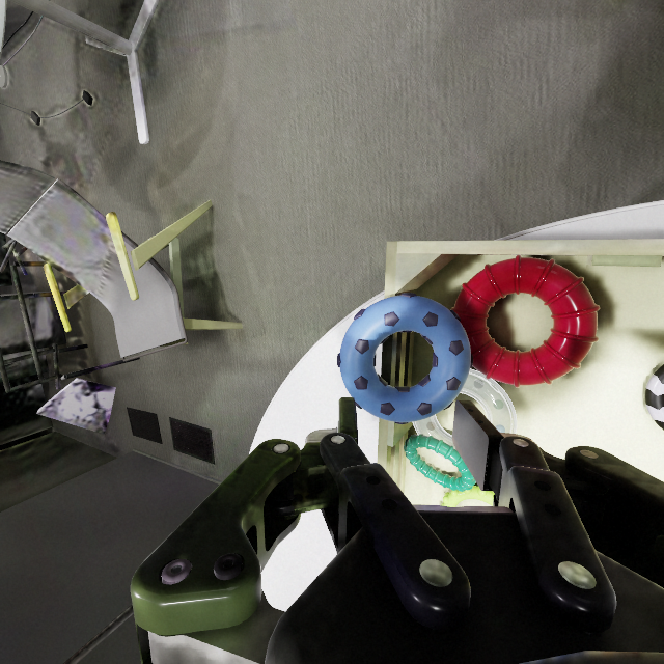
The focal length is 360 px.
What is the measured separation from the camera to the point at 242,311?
191.0cm

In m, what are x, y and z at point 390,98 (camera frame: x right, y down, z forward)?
(0.216, -0.860, 1.317)

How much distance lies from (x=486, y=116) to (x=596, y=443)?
1241 millimetres

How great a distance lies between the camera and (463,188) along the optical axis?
4.075 ft

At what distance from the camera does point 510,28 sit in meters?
1.094

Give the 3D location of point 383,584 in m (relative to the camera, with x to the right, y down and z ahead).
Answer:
(0.010, 0.049, 0.070)

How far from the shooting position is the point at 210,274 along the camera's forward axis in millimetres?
1991

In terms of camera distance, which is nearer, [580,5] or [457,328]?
[457,328]

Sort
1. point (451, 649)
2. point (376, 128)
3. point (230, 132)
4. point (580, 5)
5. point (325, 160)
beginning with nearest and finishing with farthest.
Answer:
point (451, 649), point (580, 5), point (376, 128), point (325, 160), point (230, 132)

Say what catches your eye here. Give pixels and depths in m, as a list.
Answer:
- blue ring (374, 393): 0.256 m
- green ring (455, 481): 0.302 m
- red ring (568, 296): 0.231 m

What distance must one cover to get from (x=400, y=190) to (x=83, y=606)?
2093 millimetres

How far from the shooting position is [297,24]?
4.786 feet

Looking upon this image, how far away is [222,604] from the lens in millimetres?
65

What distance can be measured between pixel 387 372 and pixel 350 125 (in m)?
1.417

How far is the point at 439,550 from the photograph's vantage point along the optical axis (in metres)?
0.069

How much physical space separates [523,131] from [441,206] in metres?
0.320

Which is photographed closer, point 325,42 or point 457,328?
point 457,328

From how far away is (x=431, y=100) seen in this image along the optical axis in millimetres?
1247
